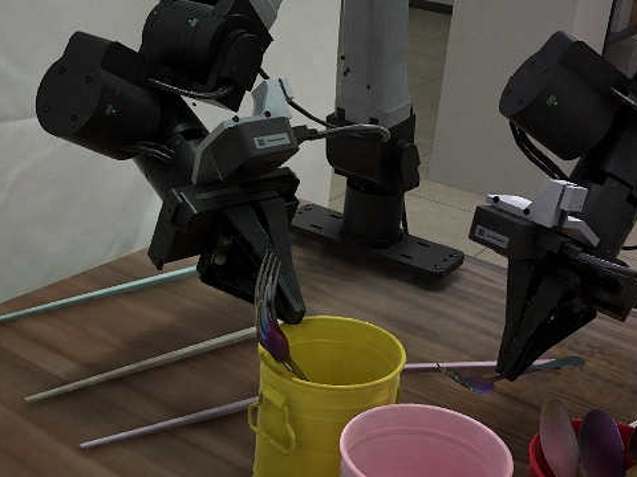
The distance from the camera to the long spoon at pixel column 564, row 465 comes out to 431mm.
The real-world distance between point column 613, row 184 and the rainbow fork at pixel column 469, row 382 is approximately 170mm.
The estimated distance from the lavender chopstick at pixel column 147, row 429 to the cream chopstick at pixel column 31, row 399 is 95mm.
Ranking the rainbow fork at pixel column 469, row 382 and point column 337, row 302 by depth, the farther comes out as point column 337, row 302.
